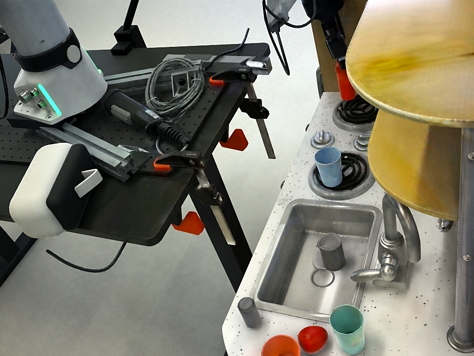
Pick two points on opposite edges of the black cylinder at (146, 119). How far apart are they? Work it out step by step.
True size ≈ 4.0 cm
Edge pixels: (142, 128), (152, 111)
Apparent size = √((152 - 142)² + (128 - 111)²) = 20 px
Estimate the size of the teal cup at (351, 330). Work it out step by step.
True size ≈ 7.6 cm
Edge pixels: (340, 305), (360, 351)
Apparent size = √((360 - 340)² + (351 - 305)²) = 50 px
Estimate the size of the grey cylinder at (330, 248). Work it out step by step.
True size ≈ 7.4 cm
Edge pixels: (325, 233), (339, 270)
Apparent size = √((339 - 325)² + (270 - 233)²) = 40 px
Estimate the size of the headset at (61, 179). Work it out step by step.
True size ≈ 18.9 cm
Edge pixels: (31, 237), (81, 143)
Apparent size = √((81 - 31)² + (237 - 143)²) = 106 px
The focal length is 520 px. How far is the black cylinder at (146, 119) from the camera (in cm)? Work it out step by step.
Depth = focal length × true size / apparent size = 520 × 4.0 / 20 = 104.0 cm
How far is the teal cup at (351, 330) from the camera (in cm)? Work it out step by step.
Depth = focal length × true size / apparent size = 520 × 7.6 / 50 = 79.0 cm
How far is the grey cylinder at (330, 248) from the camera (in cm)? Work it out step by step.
Depth = focal length × true size / apparent size = 520 × 7.4 / 40 = 96.2 cm
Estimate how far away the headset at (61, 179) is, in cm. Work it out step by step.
Depth = focal length × true size / apparent size = 520 × 18.9 / 106 = 92.7 cm
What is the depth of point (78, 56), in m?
1.05
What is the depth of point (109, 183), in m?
1.00
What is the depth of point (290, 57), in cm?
251.8
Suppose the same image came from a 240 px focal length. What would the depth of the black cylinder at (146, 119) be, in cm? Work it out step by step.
Depth = focal length × true size / apparent size = 240 × 4.0 / 20 = 48.0 cm
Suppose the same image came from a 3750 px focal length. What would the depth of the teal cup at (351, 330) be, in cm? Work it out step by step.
Depth = focal length × true size / apparent size = 3750 × 7.6 / 50 = 570.0 cm
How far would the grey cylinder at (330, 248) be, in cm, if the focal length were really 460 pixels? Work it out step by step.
Depth = focal length × true size / apparent size = 460 × 7.4 / 40 = 85.1 cm
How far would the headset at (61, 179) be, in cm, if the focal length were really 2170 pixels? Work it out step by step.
Depth = focal length × true size / apparent size = 2170 × 18.9 / 106 = 386.9 cm
